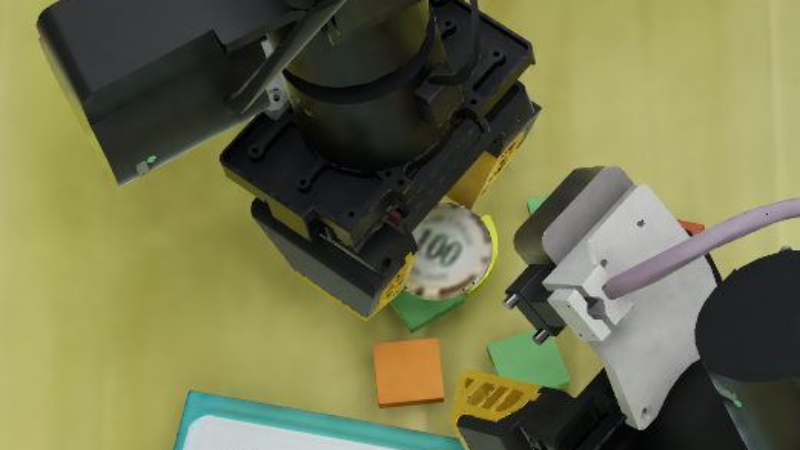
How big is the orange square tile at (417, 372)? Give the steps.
Real span ≈ 2.5 cm
Opposite edges: (376, 376), (440, 370)
Span in pixels = sqrt((440 - 376)^2 + (376 - 370)^2) = 64 px
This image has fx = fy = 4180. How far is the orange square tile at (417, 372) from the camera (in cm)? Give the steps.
Depth = focal length * real span / span in pixels = 4180 * 2.5 / 64 = 163.3 cm
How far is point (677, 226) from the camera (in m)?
1.44
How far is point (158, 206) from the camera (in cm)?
165.2
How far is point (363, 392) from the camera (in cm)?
162.0
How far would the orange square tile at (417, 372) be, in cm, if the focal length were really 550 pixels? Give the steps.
Depth = focal length * real span / span in pixels = 550 * 2.5 / 64 = 21.5 cm
